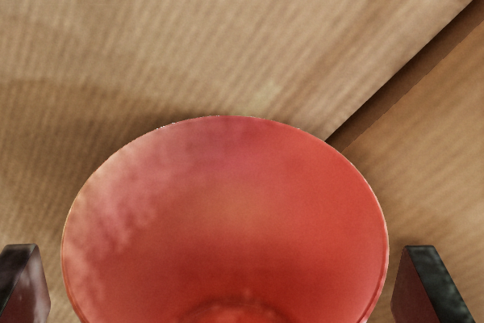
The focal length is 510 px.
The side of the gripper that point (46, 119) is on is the left.
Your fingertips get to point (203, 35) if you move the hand 4 mm to the left, 51 mm up and 18 mm forward.
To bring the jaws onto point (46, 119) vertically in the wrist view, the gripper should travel 19 mm up.
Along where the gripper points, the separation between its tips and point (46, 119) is 35 mm.
